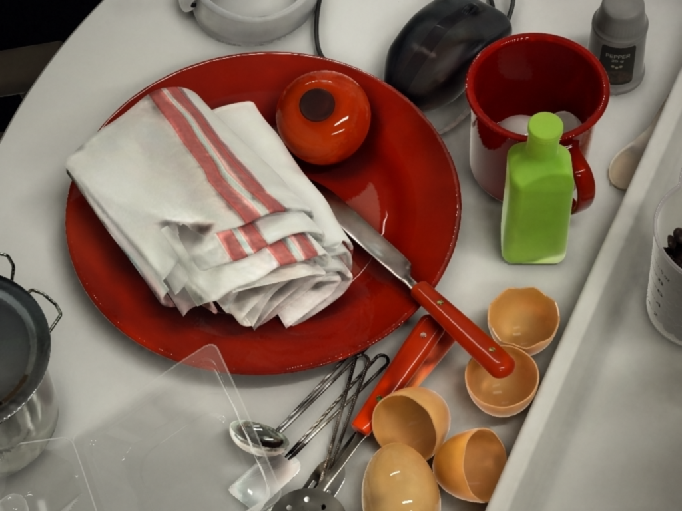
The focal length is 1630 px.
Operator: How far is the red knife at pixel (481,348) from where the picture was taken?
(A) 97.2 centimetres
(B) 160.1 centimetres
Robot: A
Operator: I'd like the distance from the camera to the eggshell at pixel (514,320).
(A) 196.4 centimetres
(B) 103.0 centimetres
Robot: B
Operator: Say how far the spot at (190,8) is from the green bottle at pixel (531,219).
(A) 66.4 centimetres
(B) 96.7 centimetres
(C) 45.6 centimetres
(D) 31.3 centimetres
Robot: D
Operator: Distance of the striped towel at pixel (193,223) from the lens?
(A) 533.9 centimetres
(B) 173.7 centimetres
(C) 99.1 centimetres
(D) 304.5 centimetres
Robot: C
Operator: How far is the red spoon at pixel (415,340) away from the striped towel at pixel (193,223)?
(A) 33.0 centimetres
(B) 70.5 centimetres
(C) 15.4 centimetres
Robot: C
